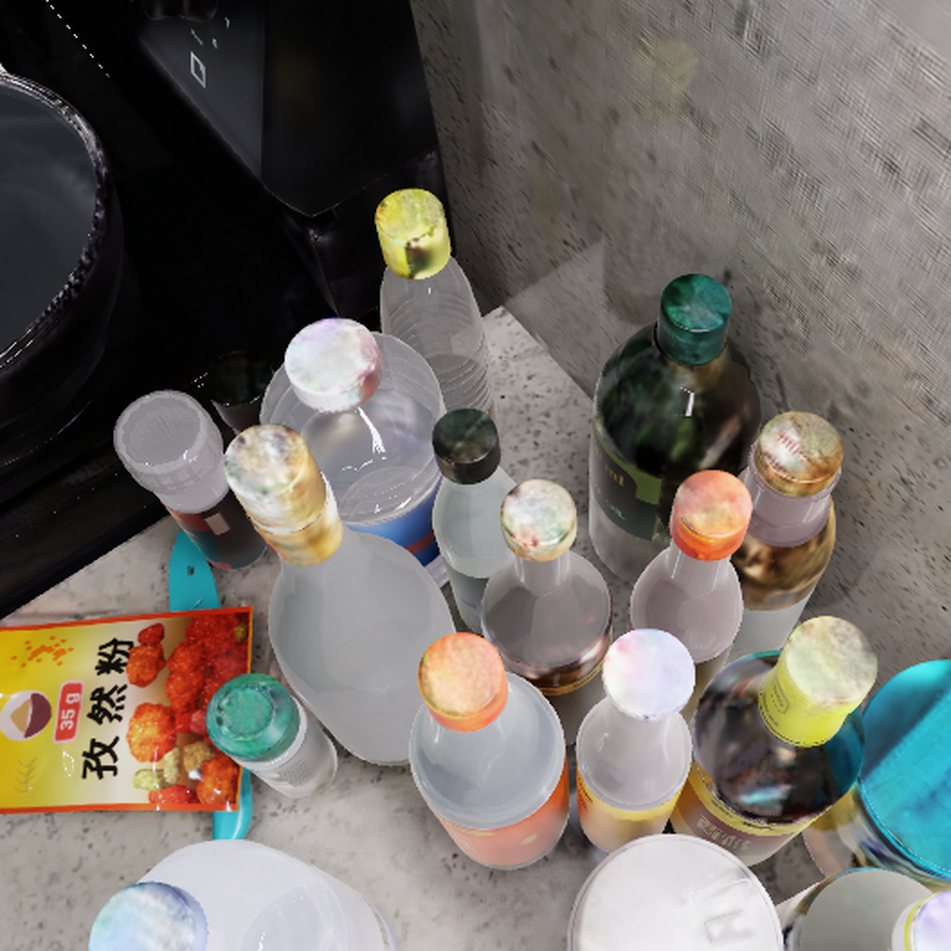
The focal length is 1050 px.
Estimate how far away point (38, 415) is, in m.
0.673
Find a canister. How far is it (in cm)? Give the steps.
Pixel: (661, 941)
Opposite edges: (566, 935), (781, 935)
Apparent span = 781 - 566 = 215 px
Real span ≈ 8.7 cm
Distance = focal length * real span / apparent span = 1050 * 8.7 / 215 = 42.5 cm
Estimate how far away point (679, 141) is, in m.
0.432
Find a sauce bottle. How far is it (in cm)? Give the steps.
Pixel: (507, 815)
Opposite edges: (425, 803), (565, 751)
Apparent span = sqrt((565 - 425)^2 + (803 - 751)^2) = 149 px
Real span ≈ 6.3 cm
Distance = focal length * real span / apparent span = 1050 * 6.3 / 149 = 44.4 cm
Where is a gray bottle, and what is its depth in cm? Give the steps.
Pixel: (328, 613)
Opposite edges: (279, 662), (434, 581)
Apparent span = sqrt((434 - 279)^2 + (662 - 581)^2) = 175 px
Real span ≈ 7.8 cm
Distance = focal length * real span / apparent span = 1050 * 7.8 / 175 = 46.8 cm
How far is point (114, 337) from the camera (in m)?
0.661
